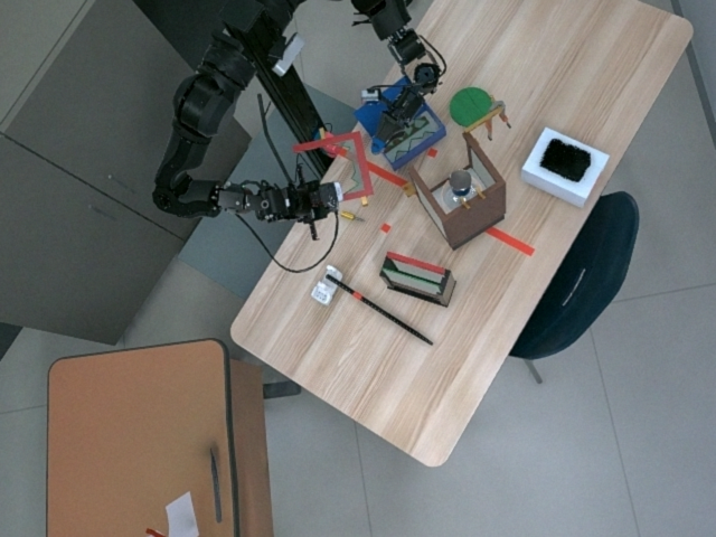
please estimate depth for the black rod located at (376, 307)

1.65 m

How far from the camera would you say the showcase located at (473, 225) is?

1.56 m

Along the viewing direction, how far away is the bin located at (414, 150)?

1.70 m

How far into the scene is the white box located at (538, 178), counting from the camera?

1.59 m

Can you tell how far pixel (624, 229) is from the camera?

1.55 m

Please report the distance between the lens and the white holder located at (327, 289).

1.67 m

